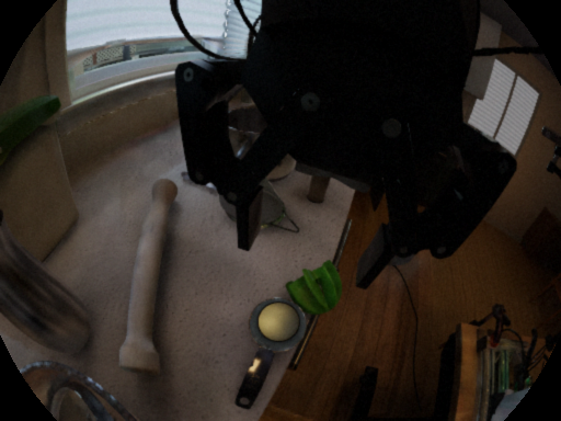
the wooden pestle at (145,273) distance from viewpoint = 18.9 cm.
the tall metal container at (70,322) distance from viewpoint = 11.6 cm.
the green lemon reamer at (301,284) distance from viewpoint = 21.0 cm.
the surface at (87,247) distance from viewpoint = 22.8 cm.
